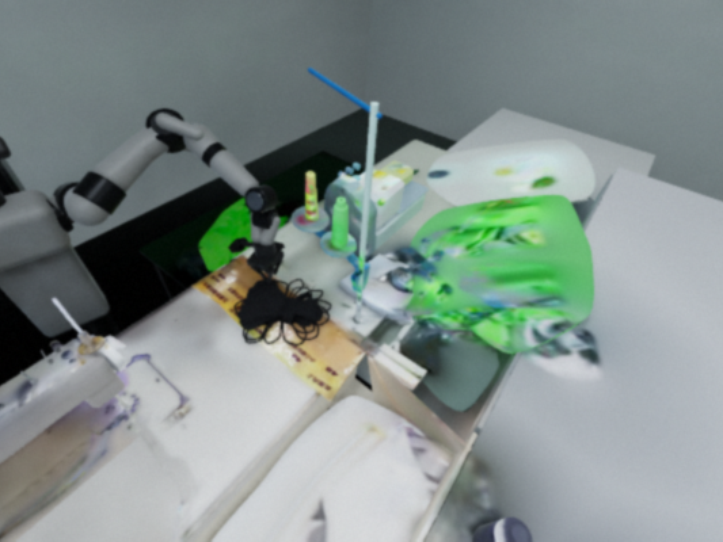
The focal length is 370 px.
Judging from the image, how far is the cardboard strip at pixel (324, 358) from the thread stand at pixel (327, 245)? Don't use digits. -> three hundred millimetres
Judging from the image, how far is the surface at (181, 125) from the surface at (512, 178)? Don't use digits. -> one thousand three hundred sixty-eight millimetres
Judging from the image, how far is the surface at (217, 275) from the surface at (206, 243)? Don't use digits. -> four hundred seventy-seven millimetres
Judging from the image, how far is the surface at (105, 199) from the surface at (107, 138)? Don't use digits. -> one thousand six hundred sixty-five millimetres
I want to know how far the cardboard strip at pixel (324, 358) is from the camera. Don't use digits. -> nine hundred seventy-eight millimetres
Nearer to camera: the thread stand at pixel (327, 245), or the surface at (512, 178)? -> the thread stand at pixel (327, 245)
Check if the surface at (217, 275) is closer to camera than the surface at (206, 243). (Y/N) -> Y
